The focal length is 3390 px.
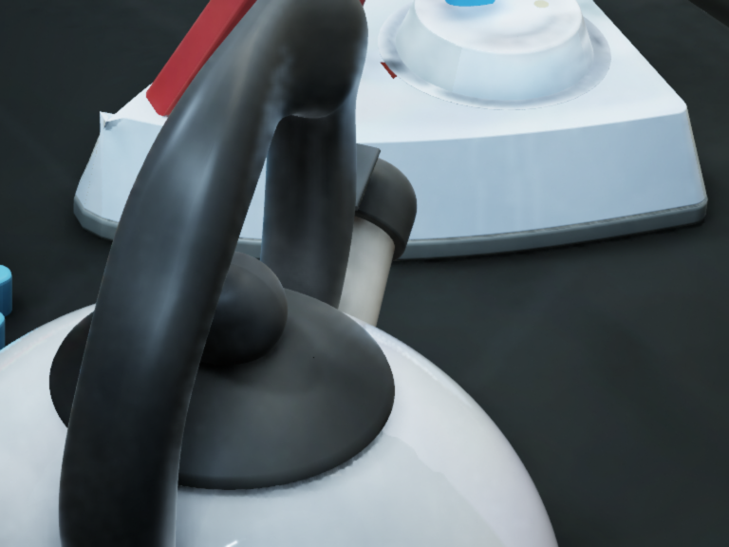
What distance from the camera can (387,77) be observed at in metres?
0.69

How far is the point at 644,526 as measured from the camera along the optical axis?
24.34 inches

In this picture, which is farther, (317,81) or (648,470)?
(648,470)

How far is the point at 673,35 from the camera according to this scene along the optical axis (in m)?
0.76

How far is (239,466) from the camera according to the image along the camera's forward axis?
509 millimetres

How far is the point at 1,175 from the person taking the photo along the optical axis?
0.70 meters

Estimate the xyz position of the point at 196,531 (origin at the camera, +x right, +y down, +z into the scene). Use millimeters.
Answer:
(-25, 38, 506)

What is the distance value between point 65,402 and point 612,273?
19.1 cm

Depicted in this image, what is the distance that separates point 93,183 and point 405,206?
11.1 cm

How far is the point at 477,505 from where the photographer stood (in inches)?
20.81

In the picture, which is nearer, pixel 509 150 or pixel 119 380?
pixel 119 380

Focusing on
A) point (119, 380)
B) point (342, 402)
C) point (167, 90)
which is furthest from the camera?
point (167, 90)

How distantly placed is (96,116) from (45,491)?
0.22m

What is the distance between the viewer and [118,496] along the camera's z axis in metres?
0.48

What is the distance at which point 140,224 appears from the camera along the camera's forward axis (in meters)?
0.48

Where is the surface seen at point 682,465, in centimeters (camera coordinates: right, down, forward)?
(6.0, 3.6, 63.4)

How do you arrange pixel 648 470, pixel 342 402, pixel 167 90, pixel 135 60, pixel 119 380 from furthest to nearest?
pixel 135 60
pixel 167 90
pixel 648 470
pixel 342 402
pixel 119 380

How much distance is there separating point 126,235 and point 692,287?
0.22 m

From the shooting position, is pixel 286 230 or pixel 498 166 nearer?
pixel 286 230

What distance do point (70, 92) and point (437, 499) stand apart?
0.23 meters

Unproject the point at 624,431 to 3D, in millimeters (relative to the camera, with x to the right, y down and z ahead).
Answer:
(49, 30, 641)

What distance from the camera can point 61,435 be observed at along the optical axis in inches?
20.43

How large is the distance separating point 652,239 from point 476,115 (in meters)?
0.05
